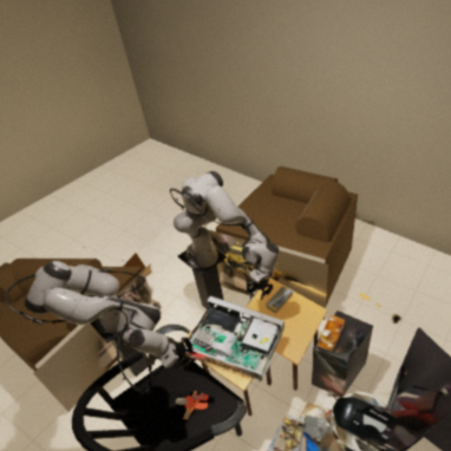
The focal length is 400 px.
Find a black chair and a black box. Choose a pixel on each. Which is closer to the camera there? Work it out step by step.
Black chair: at (157, 433), depth ~ 186.0 cm
Black box: at (332, 379), depth ~ 224.1 cm
Compare the depths: 186.0 < 224.1
Closer to the camera: black chair
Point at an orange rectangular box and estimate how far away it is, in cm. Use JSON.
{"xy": [338, 324], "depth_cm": 219.5}
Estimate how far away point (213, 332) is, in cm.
209.2
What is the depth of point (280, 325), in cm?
205.7
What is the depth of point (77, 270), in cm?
177.6
